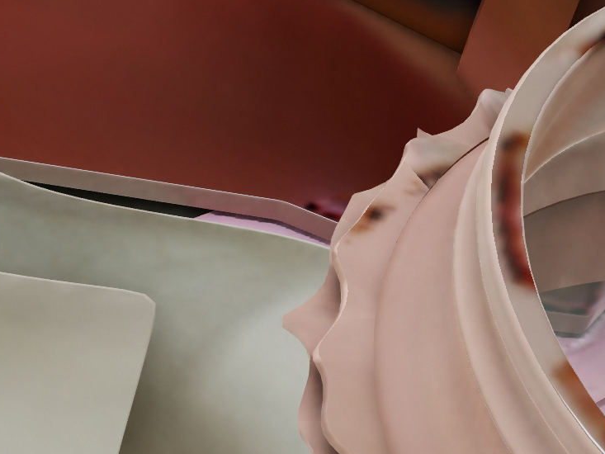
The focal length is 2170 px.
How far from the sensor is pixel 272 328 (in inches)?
12.25

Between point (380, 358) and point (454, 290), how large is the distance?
1.3cm

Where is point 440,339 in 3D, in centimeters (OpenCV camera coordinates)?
(1.2, 1.0, 18.6)

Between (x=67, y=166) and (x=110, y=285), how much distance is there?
0.073m

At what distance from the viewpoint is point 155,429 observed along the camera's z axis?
1.087ft

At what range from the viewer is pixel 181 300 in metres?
0.314

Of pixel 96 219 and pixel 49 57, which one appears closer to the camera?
pixel 96 219

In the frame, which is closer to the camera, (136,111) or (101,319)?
(101,319)

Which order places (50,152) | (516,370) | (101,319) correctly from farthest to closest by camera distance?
(50,152) > (101,319) > (516,370)

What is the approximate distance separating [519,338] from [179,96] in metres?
0.242

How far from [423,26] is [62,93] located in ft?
0.245

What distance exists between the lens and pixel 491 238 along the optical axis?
0.172m

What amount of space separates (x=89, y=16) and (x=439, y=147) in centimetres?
21.1

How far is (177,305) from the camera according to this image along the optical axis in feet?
1.034

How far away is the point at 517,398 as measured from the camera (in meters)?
0.172

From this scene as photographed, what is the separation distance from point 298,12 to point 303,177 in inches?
1.70

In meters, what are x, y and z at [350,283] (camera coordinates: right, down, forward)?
(0.004, 0.005, 0.195)

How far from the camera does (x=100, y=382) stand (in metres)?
0.282

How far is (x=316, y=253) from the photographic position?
30.1 cm

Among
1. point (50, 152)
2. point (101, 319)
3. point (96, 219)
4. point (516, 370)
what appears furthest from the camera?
point (50, 152)

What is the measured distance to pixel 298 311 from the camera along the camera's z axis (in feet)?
0.659

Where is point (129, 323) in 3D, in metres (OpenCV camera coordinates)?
(-0.022, 0.012, 0.278)
